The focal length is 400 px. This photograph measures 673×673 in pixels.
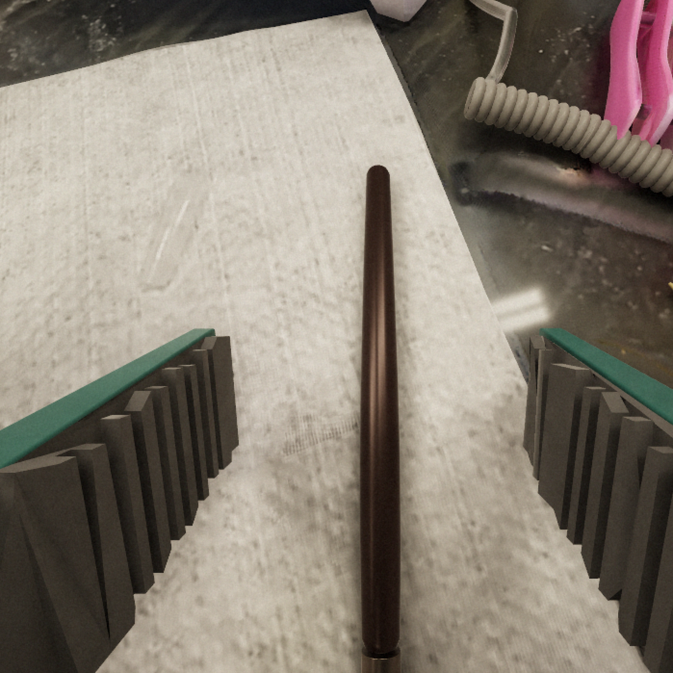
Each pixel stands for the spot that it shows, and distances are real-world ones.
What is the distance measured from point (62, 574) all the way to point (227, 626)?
0.06 meters

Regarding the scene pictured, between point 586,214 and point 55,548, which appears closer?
point 55,548

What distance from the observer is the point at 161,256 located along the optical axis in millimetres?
111

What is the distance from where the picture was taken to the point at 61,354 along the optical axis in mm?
107

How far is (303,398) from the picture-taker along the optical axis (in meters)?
0.10

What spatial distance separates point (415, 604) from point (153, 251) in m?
0.10

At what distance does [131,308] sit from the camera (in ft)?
0.35

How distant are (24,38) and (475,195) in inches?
6.58

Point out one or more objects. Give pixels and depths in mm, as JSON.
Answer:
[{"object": "grey coiled cable", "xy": [538, 111], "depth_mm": 96}]

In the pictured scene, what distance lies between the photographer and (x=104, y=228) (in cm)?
11.6

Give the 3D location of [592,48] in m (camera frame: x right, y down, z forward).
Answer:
(0.088, -0.099, 0.116)

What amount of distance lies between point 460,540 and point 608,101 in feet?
0.42

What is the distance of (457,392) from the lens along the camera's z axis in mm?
92

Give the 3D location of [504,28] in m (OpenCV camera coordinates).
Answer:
(0.051, -0.091, 0.102)

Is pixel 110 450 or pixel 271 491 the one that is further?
pixel 271 491

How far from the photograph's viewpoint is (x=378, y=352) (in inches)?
3.47

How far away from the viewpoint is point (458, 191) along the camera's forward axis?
0.11m
